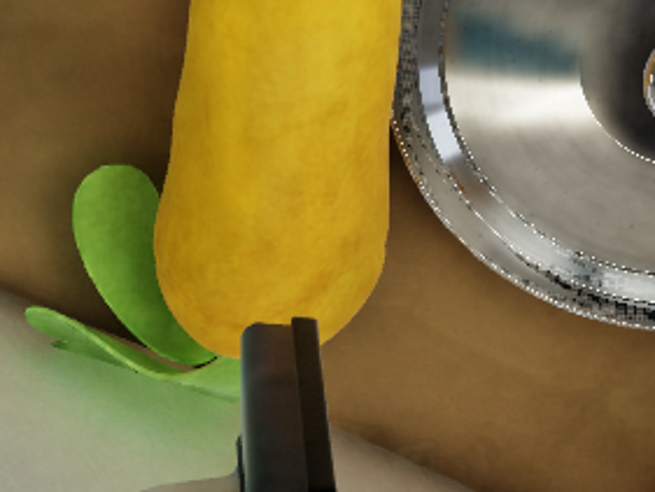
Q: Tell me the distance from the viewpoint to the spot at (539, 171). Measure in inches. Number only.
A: 11.4
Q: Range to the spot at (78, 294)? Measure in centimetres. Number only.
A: 31.7
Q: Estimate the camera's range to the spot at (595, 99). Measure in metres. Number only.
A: 0.280
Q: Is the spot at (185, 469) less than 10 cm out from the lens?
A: nope
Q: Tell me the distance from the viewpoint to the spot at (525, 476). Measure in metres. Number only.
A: 0.331
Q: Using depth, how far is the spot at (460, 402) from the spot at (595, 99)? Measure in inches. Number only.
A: 2.8
